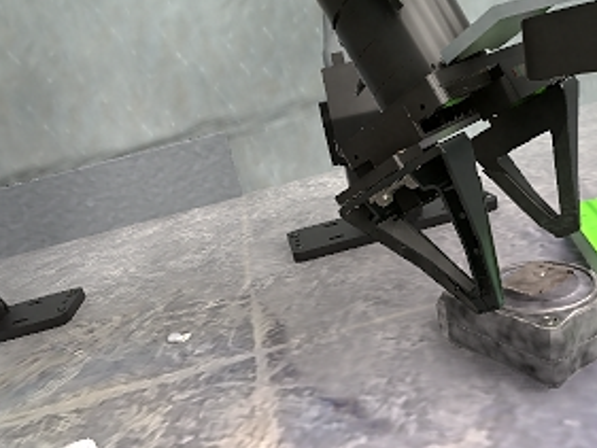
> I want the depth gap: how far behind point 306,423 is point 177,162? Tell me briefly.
Behind point 306,423, at a greater camera distance, sits point 177,162, by 0.518 m.
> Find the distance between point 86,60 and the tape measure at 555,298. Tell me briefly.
A string stretched from point 86,60 to the tape measure at 555,298 would measure 0.686 m.
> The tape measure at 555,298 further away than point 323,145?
No.
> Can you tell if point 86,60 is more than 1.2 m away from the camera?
No.
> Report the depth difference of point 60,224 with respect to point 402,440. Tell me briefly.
Along the optical axis, point 60,224 is offset behind point 402,440 by 0.550 m.
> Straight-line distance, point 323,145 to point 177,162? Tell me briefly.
The real-world distance between point 323,145 and point 177,162 is approximately 0.218 m.
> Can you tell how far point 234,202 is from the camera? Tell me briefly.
Point 234,202 is at a depth of 0.772 m.
